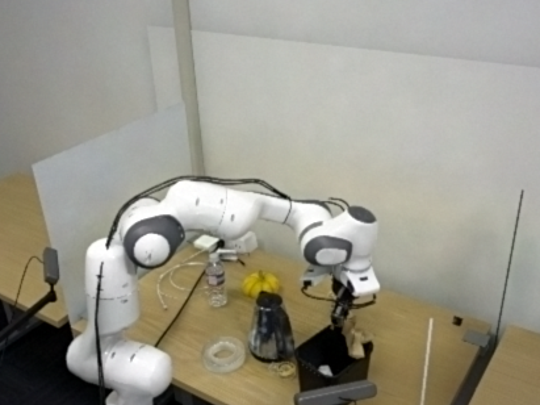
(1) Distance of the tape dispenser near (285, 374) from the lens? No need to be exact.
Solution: 6 feet
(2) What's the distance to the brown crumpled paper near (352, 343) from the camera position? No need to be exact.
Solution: 5 feet
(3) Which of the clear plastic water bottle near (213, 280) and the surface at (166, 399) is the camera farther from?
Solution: the surface at (166, 399)
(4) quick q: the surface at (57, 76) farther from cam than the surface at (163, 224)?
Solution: yes
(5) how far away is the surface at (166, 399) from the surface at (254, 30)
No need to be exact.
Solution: 5 feet
